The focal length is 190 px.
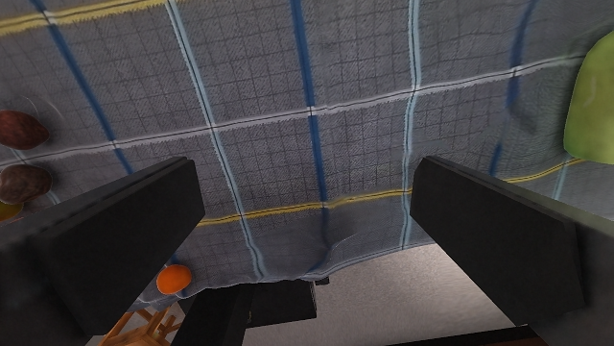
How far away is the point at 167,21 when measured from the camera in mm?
165

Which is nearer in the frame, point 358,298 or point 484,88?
point 484,88

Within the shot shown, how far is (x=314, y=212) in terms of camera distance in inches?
9.44

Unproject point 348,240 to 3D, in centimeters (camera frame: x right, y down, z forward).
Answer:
(5.8, 9.4, 25.8)

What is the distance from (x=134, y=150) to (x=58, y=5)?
0.127 m

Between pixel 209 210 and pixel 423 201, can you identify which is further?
pixel 209 210

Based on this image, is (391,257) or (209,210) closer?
(209,210)

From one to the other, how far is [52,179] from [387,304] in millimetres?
1562

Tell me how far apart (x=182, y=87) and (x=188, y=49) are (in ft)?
0.114

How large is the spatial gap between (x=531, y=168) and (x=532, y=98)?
0.288 feet

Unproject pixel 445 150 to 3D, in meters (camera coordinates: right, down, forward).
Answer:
(0.161, -0.026, 0.217)

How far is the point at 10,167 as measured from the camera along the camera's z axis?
18.6 centimetres

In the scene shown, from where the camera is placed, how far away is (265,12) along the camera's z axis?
165mm

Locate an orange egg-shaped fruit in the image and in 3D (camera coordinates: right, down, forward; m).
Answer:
(180,276), at (-0.161, 0.131, 0.238)

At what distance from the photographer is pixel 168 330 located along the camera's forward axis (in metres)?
1.104

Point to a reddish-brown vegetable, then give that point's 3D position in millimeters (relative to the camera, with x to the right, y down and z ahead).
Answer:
[13,129], at (-259, -39, 165)

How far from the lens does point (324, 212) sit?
235 millimetres

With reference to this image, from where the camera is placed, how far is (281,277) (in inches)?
10.59

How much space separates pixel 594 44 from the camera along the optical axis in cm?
17.9
